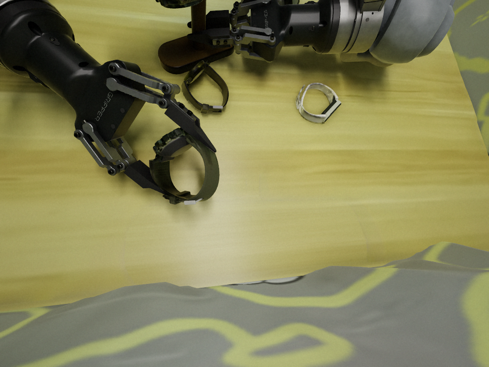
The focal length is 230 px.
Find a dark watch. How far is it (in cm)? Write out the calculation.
Position in the image: (167, 146)
Edge pixels: (166, 133), (203, 201)
Size in pixels = sqrt((203 - 166)^2 + (201 - 133)^2) = 77 px
Physical size: about 7.5 cm
Distance = focal length * physical size / size in pixels = 230 * 7.5 / 77 = 22.4 cm
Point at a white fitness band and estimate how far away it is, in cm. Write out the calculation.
Position in the image: (333, 97)
Edge pixels: (301, 88), (331, 115)
Size in pixels = sqrt((331 - 301)^2 + (115 - 88)^2) = 40 px
Physical size: about 6.5 cm
Distance = focal length * physical size / size in pixels = 230 * 6.5 / 40 = 37.4 cm
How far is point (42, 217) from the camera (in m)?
0.265
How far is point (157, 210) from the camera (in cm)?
29.1
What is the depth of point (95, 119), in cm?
22.2
